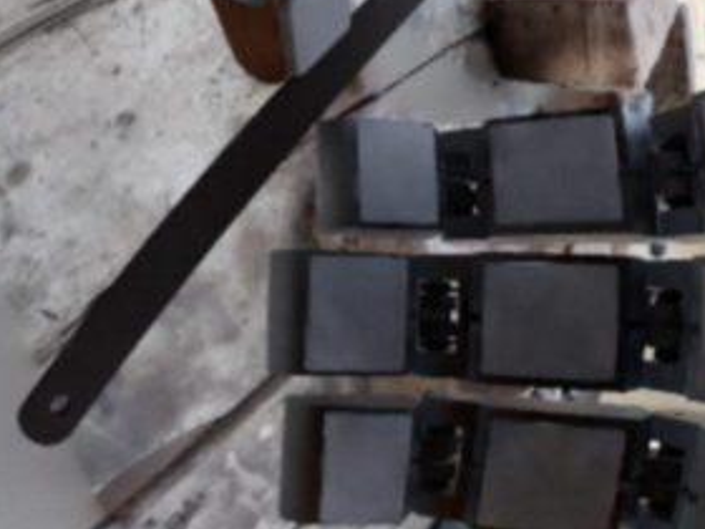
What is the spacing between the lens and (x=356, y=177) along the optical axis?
0.127m

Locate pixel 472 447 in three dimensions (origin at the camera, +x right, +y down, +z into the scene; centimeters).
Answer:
(3.1, 4.4, 12.0)

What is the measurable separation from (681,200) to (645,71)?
0.834 ft

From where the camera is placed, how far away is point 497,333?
117 mm

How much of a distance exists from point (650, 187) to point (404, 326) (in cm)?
7.3

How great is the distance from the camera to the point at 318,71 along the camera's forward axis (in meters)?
0.122

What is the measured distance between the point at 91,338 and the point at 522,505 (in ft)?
0.334

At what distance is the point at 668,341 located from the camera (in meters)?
0.110

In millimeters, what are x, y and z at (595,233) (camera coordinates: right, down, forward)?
(59, -9, 117)

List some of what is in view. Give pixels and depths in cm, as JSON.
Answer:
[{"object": "black flat blade", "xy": [112, 318], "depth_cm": 9.5}, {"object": "brick", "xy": [537, 36], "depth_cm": 31.7}]

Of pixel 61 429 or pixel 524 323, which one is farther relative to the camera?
pixel 524 323

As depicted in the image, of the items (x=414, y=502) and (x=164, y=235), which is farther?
(x=414, y=502)

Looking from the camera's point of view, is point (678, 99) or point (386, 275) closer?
point (386, 275)

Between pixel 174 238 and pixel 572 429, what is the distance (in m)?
0.097

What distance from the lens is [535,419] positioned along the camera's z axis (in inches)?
4.37

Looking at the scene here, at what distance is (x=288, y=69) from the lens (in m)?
0.110

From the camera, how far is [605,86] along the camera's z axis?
1.030 ft

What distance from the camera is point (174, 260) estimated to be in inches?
4.10
